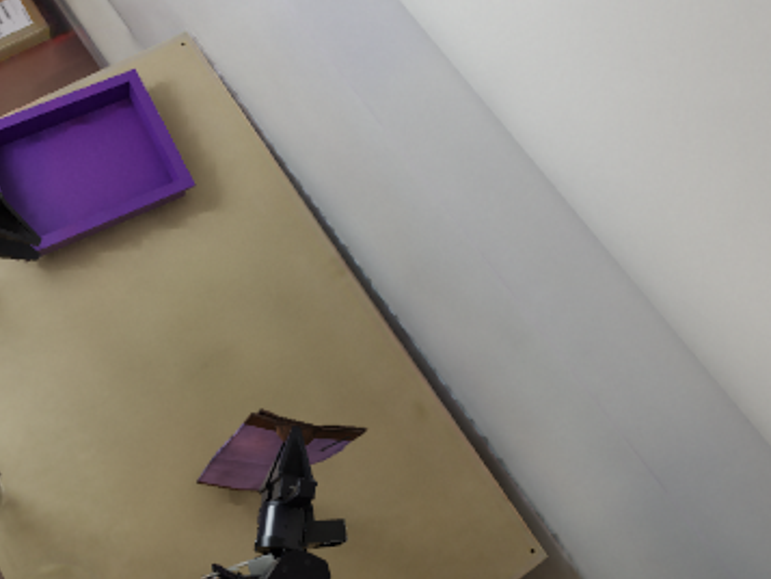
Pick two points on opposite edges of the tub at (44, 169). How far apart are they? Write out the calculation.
Physical size ≈ 27.1 cm
Edges: (53, 99), (107, 228)
Size in the image = √((107 - 53)² + (228 - 99)²) = 140 px
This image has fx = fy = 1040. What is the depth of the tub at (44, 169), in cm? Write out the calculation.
Depth = focal length · physical size / size in the image = 1040 · 27.1 / 140 = 201.3 cm
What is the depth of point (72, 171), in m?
1.986
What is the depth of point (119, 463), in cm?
175.8
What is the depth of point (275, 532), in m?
1.207
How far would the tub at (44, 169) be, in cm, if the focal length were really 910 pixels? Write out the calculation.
Depth = focal length · physical size / size in the image = 910 · 27.1 / 140 = 176.2 cm
